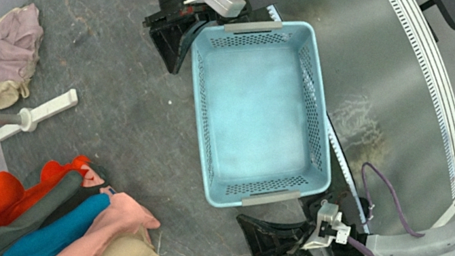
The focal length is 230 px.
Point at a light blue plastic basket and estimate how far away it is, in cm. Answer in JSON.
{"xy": [262, 142], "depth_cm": 44.4}
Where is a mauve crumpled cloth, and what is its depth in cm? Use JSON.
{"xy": [26, 35], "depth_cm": 35.9}
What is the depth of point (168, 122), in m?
0.435
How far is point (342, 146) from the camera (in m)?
0.458
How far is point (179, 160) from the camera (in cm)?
42.9
